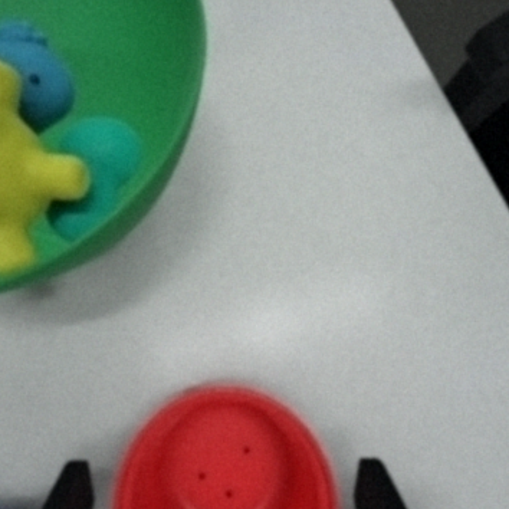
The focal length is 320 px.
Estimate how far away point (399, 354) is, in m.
0.149
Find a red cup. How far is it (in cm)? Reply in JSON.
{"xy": [194, 480], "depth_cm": 13.6}
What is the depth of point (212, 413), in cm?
14.2
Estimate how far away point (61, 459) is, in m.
0.140
